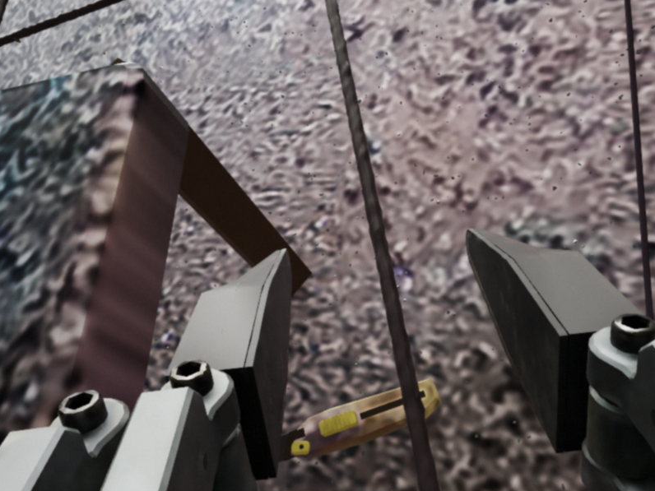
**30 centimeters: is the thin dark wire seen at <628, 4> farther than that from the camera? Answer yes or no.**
yes

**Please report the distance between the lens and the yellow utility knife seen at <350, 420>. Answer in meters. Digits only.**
0.377

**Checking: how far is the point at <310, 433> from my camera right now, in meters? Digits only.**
0.387

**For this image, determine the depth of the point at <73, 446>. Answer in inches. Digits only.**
2.4

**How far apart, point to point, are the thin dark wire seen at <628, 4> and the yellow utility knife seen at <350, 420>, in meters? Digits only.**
0.402

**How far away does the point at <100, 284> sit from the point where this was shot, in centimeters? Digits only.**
20.0

